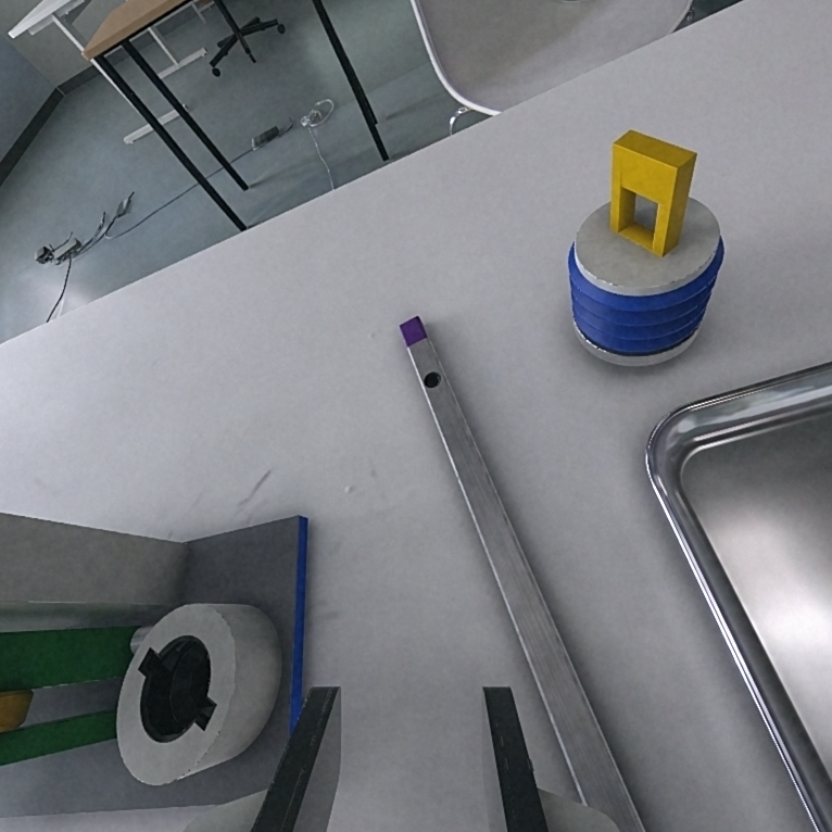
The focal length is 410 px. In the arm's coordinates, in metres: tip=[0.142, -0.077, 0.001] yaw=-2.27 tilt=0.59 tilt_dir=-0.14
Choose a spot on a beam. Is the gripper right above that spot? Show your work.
Beam: pixel (589, 748)
Going straight down, the gripper lands at: (485, 680)
Offset right in the picture ≈ 0.036 m
Offset up in the picture ≈ -0.017 m
Picture right, in the arm's axes = (cos(yaw), sin(yaw)) = (cos(-2.27), sin(-2.27)) = (-0.644, -0.765)
Picture up, in the arm's axes = (-sin(yaw), cos(yaw)) = (0.765, -0.644)
Move = offset right · picture right + offset up · picture up = 0.036 · (-0.644, -0.765) + (-0.017) · (0.765, -0.644) = (-0.036, -0.017) m
Target = tip + move = (0.142, -0.077) + (-0.036, -0.017) = (0.106, -0.094) m
Length of the move = √((-0.036)² + (-0.017)²) = 0.040 m
Lined up (within 0.02 m)? 0.040 ≥ 0.02, so no
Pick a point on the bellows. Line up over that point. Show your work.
Bellows: pixel (635, 243)
Going straight down, the gripper lands at: (485, 680)
Offset right in the picture ≈ 0.084 m
Offset up in the picture ≈ 0.146 m
Picture right, in the arm's axes = (cos(yaw), sin(yaw)) = (cos(-2.27), sin(-2.27)) = (-0.644, -0.765)
Picture up, in the arm's axes = (-sin(yaw), cos(yaw)) = (0.765, -0.644)
Move = offset right · picture right + offset up · picture up = 0.084 · (-0.644, -0.765) + 0.146 · (0.765, -0.644) = (0.058, -0.158) m
Target = tip + move = (0.142, -0.077) + (0.058, -0.158) = (0.200, -0.235) m
Length of the move = √(0.058² + (-0.158)²) = 0.168 m
Lined up before moving (within 0.02 m)? 0.168 ≥ 0.02, so no
